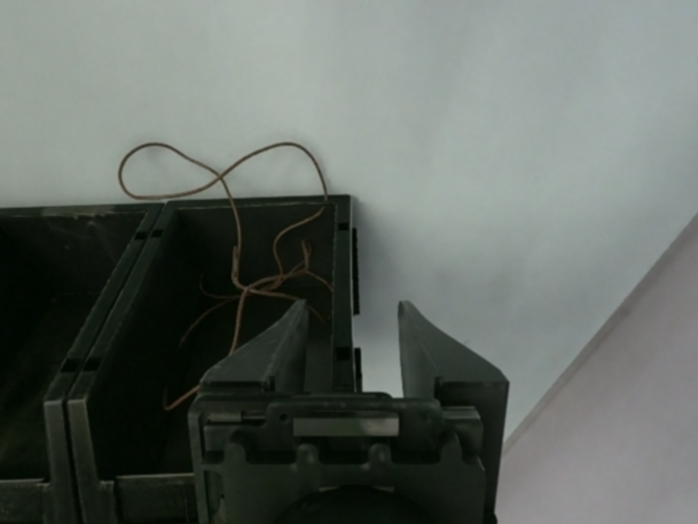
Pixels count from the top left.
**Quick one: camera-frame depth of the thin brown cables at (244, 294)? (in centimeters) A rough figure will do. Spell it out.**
twenty centimetres

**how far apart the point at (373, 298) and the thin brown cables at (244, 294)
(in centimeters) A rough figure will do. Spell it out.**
fifteen centimetres

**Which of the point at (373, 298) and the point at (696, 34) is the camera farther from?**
the point at (373, 298)

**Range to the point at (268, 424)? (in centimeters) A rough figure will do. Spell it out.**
twelve centimetres

